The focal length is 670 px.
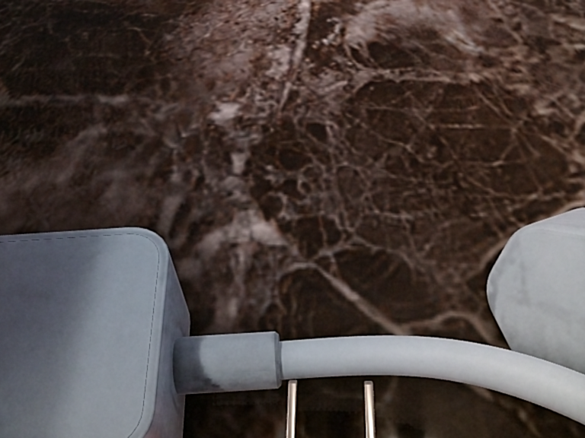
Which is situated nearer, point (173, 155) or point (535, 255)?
point (535, 255)

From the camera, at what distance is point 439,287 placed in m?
0.14

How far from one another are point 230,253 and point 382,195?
0.04 m

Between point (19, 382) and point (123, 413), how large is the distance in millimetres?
18

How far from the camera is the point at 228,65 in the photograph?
19.8 centimetres

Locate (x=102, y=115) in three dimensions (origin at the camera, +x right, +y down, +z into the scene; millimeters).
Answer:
(-52, -29, 186)

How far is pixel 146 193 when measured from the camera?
167mm

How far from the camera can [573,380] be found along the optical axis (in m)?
0.10

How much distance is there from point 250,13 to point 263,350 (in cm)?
13.2

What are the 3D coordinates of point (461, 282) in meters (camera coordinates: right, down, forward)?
(0.036, 0.014, 0.145)

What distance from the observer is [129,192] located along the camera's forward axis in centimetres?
16.7

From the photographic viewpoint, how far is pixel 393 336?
4.53 inches

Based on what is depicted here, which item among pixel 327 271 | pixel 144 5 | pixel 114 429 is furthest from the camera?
pixel 144 5

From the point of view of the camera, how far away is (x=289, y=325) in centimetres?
14.1

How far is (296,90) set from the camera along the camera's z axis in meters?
0.19

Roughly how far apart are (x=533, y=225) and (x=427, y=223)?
0.04 m

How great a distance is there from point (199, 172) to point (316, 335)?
55 millimetres

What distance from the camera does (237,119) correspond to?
182mm

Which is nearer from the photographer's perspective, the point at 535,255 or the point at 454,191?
the point at 535,255

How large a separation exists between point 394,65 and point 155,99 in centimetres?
6.9

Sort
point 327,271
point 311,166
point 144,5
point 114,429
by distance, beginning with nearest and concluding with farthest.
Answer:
point 114,429 → point 327,271 → point 311,166 → point 144,5

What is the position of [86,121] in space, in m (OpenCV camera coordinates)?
(-0.057, -0.027, 0.185)

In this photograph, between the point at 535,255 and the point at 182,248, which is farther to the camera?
the point at 182,248
